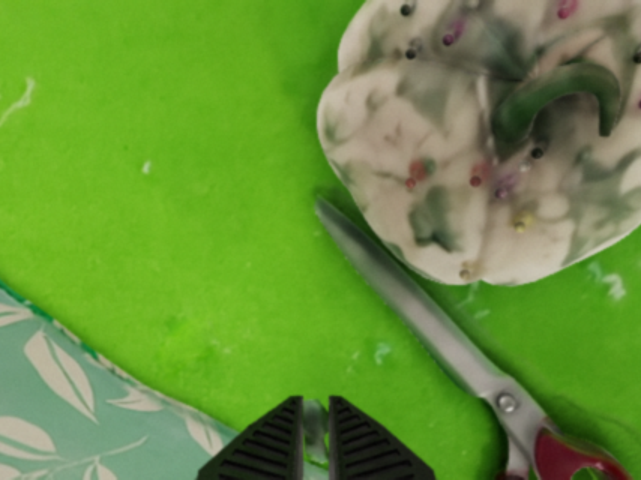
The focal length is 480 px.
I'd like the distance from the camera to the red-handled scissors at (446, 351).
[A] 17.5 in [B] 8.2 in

B

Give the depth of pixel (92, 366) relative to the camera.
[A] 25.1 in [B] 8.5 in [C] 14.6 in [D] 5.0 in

B

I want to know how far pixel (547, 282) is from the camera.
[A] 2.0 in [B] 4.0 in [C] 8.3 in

C

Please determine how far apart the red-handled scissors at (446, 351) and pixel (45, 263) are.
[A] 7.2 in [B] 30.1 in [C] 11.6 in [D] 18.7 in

A

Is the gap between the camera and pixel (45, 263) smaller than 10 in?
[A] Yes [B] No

A

